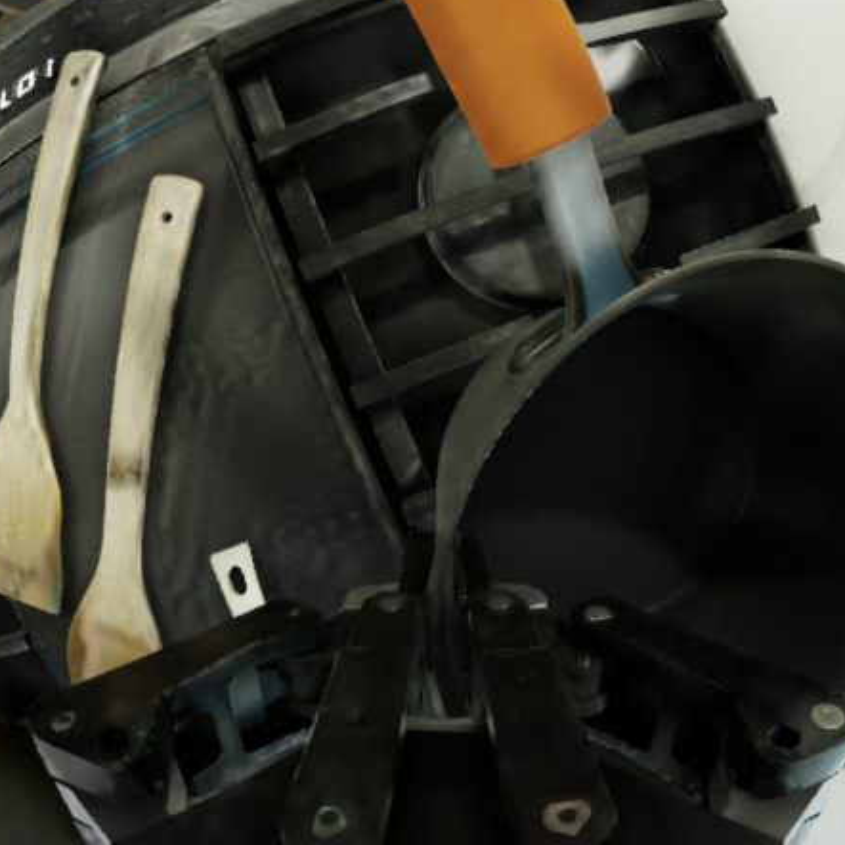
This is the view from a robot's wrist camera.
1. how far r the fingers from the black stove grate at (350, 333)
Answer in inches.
5.7
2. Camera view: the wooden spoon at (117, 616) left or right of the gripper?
left
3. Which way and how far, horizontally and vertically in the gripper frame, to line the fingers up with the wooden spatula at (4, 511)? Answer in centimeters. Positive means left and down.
23.3, 3.4
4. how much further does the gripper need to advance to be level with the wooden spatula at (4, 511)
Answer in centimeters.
9.3
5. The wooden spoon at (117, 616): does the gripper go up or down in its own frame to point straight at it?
down
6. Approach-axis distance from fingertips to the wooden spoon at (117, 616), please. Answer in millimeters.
92
